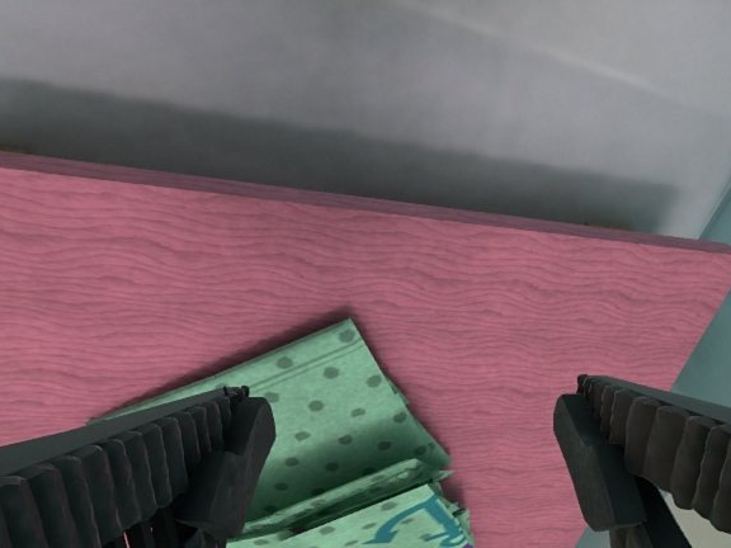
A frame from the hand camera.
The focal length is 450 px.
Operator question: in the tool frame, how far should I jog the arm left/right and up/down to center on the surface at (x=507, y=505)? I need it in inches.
Aligning the claw with the surface at (x=507, y=505) in gripper coordinates takes 2.9 inches to the right and 9.1 inches down.

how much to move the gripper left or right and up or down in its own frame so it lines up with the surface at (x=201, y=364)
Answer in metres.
The gripper should go 0.117 metres to the left and 0.063 metres down.

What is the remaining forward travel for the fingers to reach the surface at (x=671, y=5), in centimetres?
It's 23.7 centimetres.

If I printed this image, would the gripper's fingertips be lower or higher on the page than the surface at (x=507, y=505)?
The gripper's fingertips are higher in the image.

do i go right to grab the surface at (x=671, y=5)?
yes

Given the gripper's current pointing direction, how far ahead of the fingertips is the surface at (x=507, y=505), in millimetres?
Estimated 216 millimetres.

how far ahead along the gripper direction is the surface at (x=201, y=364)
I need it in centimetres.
Something like 13.9 centimetres.

